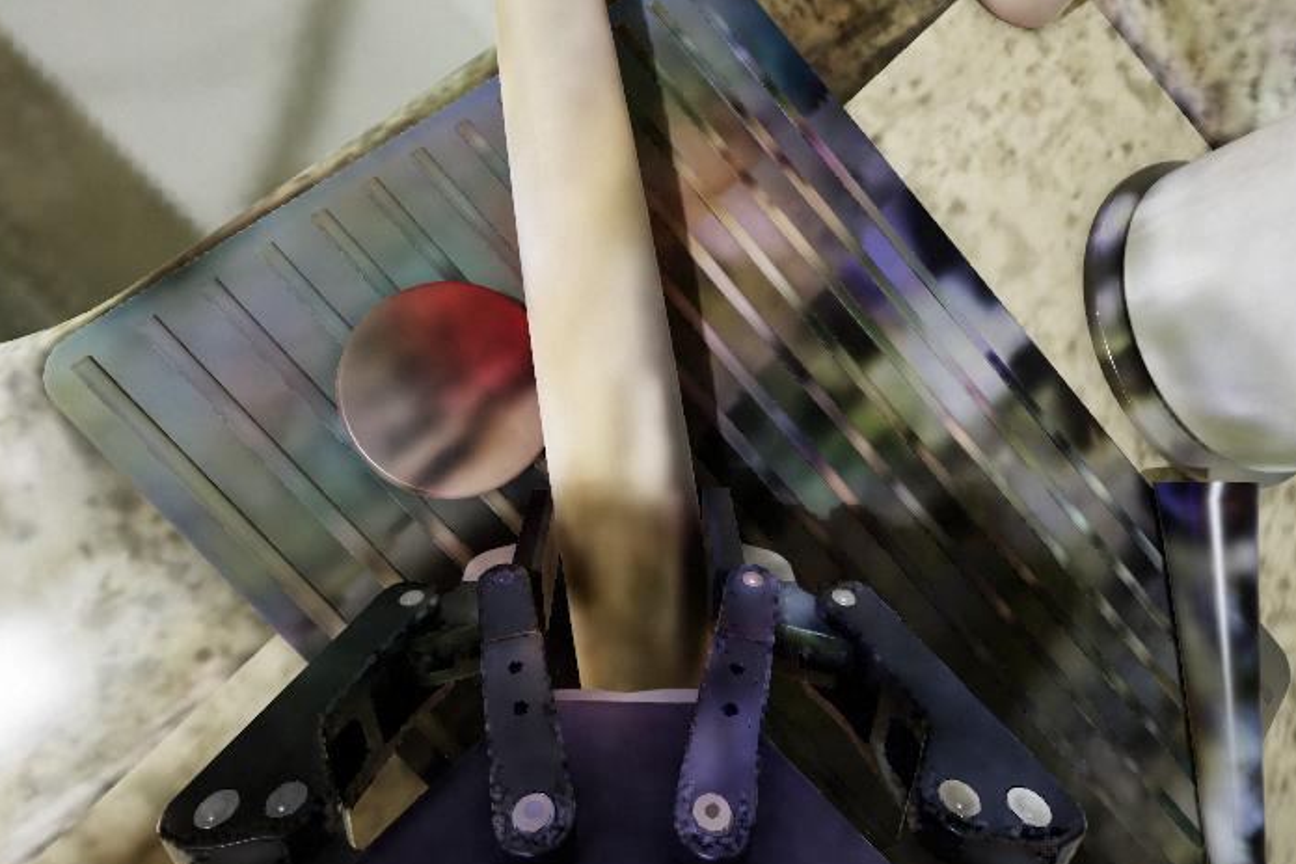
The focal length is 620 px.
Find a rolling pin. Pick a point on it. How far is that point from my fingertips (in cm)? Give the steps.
Where the fingertips would meet: pixel (630, 512), depth: about 18.7 cm
Rolling pin: pixel (606, 231), depth: about 16.2 cm
Forward = object depth - fingertip depth = 16.2 - 18.7 = -2.5 cm
Right of the fingertips: about -0.6 cm
Down from the fingertips: about -7.7 cm
Distance = sqrt(forward^2 + right^2 + down^2) = sqrt((-2.5)^2 + (-0.6)^2 + (-7.7)^2) = 8.1 cm
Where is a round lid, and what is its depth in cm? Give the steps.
Position in the image: (431, 356)
Edge pixels: (422, 283), (451, 499)
Apparent size = sqrt((451 - 422)^2 + (499 - 283)^2) = 218 px
Actual size: about 6.8 cm
Distance from the camera = focal length * actual size / apparent size = 620 * 6.8 / 218 = 19.3 cm
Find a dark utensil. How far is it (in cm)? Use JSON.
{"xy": [1231, 786], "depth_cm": 24.2}
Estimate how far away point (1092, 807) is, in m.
0.24
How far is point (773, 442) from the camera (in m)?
0.23
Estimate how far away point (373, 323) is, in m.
0.19
